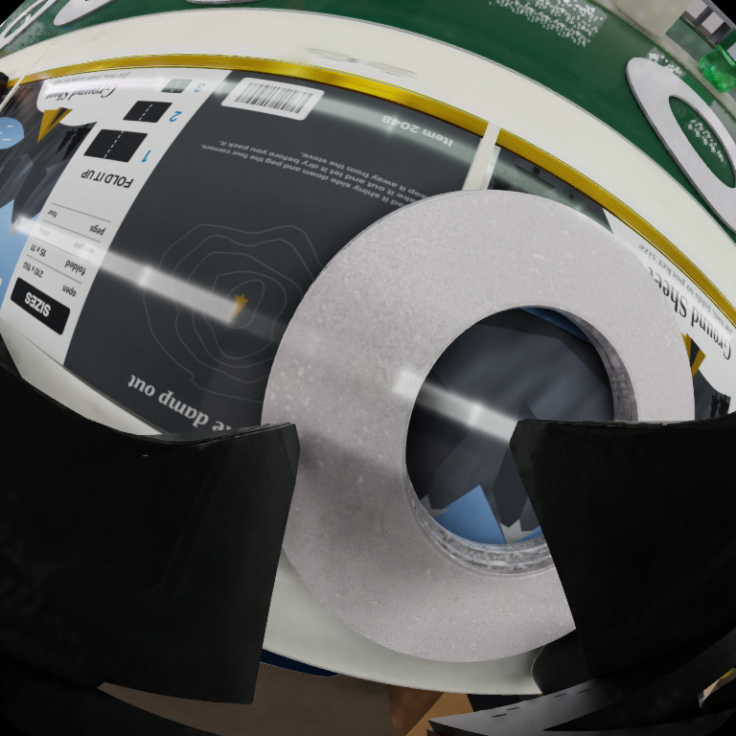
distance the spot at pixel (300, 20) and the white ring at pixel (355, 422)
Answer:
Around 24.3 cm, point to point.
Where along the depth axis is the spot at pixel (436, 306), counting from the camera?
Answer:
Around 11.4 cm.
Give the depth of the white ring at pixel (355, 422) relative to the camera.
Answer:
Roughly 11.0 cm.
